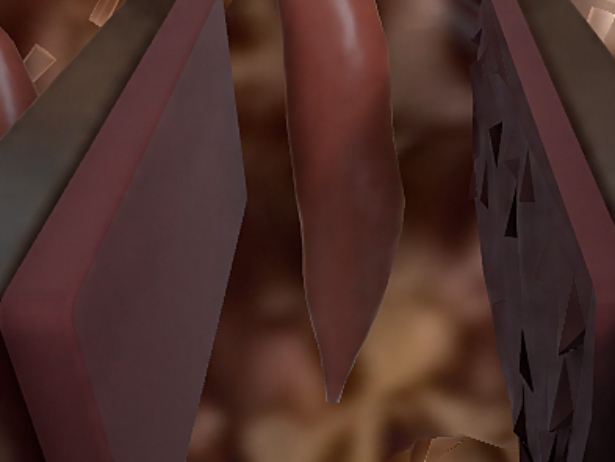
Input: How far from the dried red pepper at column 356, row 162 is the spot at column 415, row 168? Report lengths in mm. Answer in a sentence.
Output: The real-world distance between the spot at column 415, row 168 and the dried red pepper at column 356, row 162 is approximately 11 mm.
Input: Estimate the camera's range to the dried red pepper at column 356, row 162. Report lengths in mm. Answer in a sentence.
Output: Measured from the camera, the dried red pepper at column 356, row 162 is 75 mm away.
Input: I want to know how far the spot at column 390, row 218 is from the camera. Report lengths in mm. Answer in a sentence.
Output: The z-distance from the camera to the spot at column 390, row 218 is 77 mm.
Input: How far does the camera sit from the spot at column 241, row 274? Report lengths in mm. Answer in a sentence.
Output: Looking through the camera, the spot at column 241, row 274 is about 88 mm away.
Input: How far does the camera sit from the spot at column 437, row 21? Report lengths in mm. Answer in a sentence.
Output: The distance from the camera to the spot at column 437, row 21 comes out to 79 mm.
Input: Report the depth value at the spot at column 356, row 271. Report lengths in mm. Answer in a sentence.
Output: The distance between the lens and the spot at column 356, row 271 is 78 mm.
